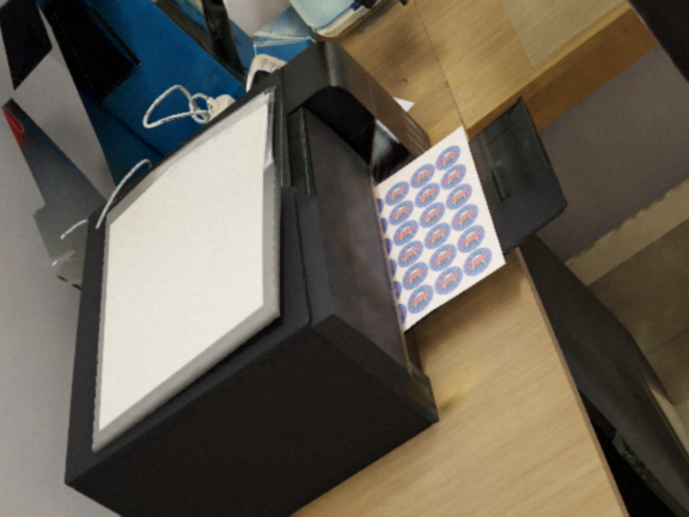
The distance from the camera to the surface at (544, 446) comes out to 96 cm.
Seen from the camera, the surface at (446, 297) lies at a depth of 107 cm.
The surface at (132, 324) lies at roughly 111 cm from the camera.
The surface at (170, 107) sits 153 cm from the camera.
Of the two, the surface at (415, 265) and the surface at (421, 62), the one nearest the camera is the surface at (415, 265).
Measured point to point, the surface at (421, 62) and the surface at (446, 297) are 44 cm apart.
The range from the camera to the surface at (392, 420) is 105 cm.
